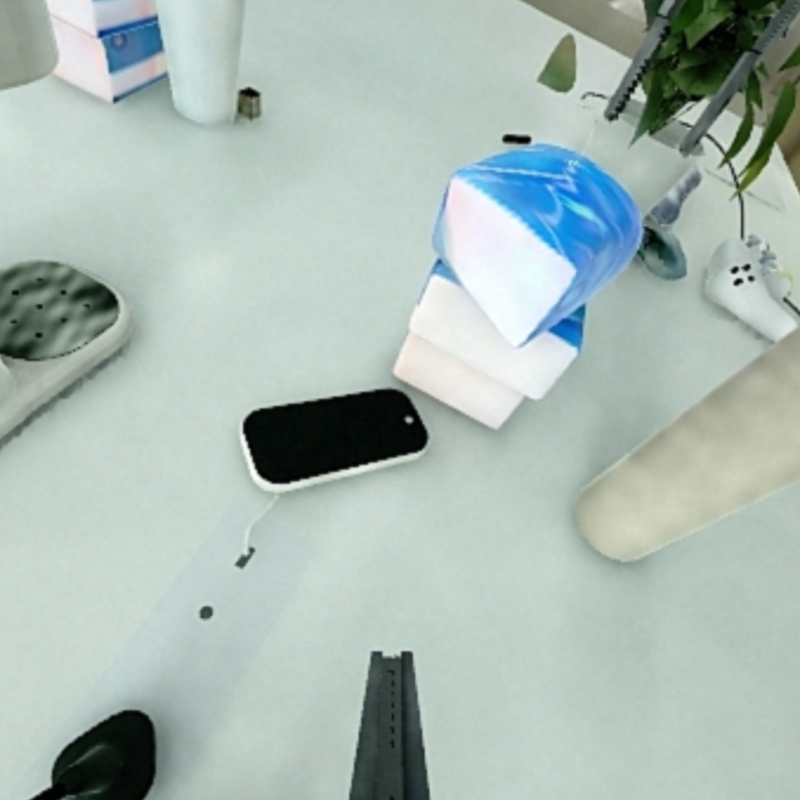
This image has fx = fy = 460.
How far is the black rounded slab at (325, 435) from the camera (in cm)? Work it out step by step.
Physical size ≈ 12.6 cm
Endpoints: (245, 456), (417, 413)
Size in pixels = √((417 - 245)² + (456 - 413)²) = 177 px
Depth = focal length · physical size / size in pixels = 460 · 12.6 / 177 = 32.7 cm
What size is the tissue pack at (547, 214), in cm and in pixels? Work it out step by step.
Physical size ≈ 10.4 cm
Endpoints: (460, 284), (604, 170)
Size in pixels = √((604 - 460)² + (284 - 170)²) = 184 px
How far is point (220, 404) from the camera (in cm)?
31.3
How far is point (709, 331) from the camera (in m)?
0.572
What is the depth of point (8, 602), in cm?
22.0
